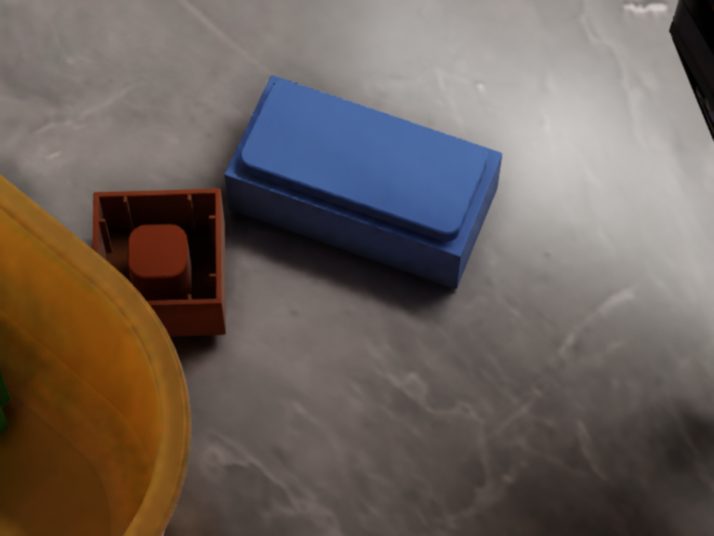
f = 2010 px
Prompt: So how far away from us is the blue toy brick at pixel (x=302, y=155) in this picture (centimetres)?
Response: 50.6 centimeters.

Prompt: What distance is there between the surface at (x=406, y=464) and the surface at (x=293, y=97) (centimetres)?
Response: 9.8 centimeters.

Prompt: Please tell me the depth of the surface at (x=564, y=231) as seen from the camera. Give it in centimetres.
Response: 52.5 centimeters.

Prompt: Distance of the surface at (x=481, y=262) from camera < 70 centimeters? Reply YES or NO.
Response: YES.

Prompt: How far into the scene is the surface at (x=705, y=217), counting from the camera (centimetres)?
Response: 52.7 centimeters.

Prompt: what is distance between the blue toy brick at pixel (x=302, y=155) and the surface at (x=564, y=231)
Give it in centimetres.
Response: 7.3 centimeters.

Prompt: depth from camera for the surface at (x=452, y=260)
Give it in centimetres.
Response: 50.2 centimeters.

